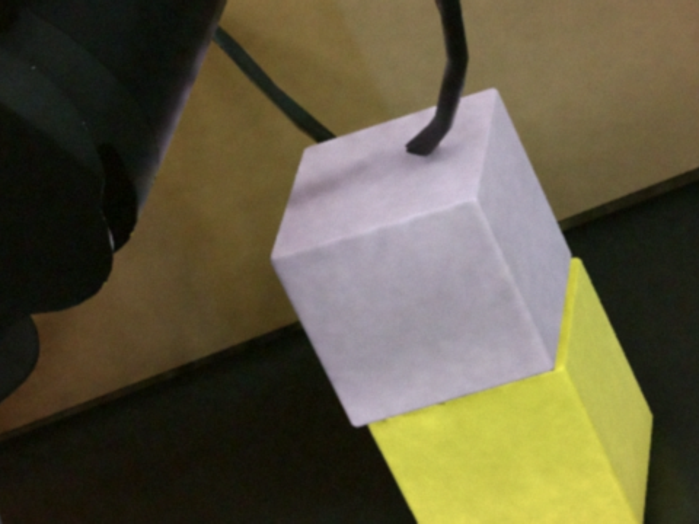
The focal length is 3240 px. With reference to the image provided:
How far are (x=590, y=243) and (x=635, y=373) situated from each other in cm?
5.1

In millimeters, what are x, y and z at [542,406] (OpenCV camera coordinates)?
(31, 23, 516)

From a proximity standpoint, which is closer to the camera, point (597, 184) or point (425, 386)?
point (425, 386)

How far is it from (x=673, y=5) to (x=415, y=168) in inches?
3.92

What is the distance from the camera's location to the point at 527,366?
0.511 metres

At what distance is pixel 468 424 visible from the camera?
0.520m

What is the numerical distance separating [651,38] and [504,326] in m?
0.107

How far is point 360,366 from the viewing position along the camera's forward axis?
1.690ft

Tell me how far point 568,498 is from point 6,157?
0.567 ft

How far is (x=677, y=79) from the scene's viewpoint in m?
0.602

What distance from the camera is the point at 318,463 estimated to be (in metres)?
0.589

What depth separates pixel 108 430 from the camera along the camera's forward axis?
0.632 metres

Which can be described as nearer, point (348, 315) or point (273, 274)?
point (348, 315)

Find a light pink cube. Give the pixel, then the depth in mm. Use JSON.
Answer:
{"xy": [485, 278], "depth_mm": 504}

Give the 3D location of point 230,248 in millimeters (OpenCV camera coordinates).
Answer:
(-23, -3, 617)

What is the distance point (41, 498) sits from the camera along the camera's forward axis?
24.40 inches

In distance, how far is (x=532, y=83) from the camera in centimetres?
60.1

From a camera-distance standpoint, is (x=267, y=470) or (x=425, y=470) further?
(x=267, y=470)
